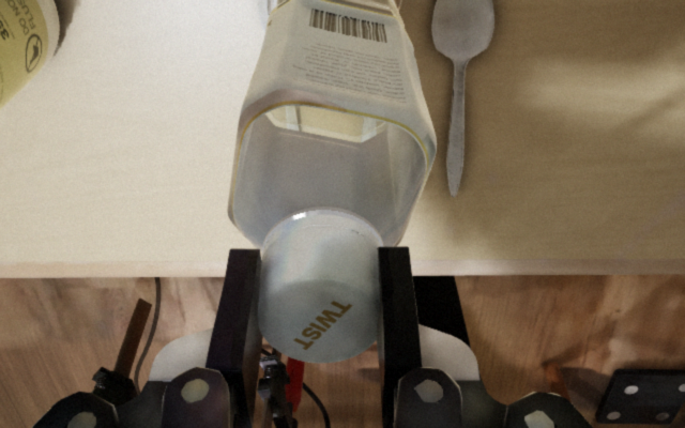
Do you think the clear bottle near [363, 110] or the spot at [458, 401] is closer to the camera? Answer: The spot at [458, 401].
Do you think the white plastic spoon near [461, 29] or the spot at [291, 338] is closer to the camera? Answer: The spot at [291, 338].
Do you think the spot at [581, 109] or the spot at [476, 272] is closer to the camera? Answer: The spot at [581, 109].
Do you think the spot at [45, 327] or the spot at [548, 29] is closer to the camera? Answer: The spot at [548, 29].
Camera-to-spot at [460, 398] range? A rough figure will do. Answer: 11 centimeters.
Please determine how far apart the clear bottle near [363, 110] and the white plastic spoon near [461, 29] are. A rough figure will do. Answer: 20 centimeters.
I'm wondering how far the spot at [460, 398] is from the spot at [45, 327]. A rough figure will do. Answer: 173 centimeters.
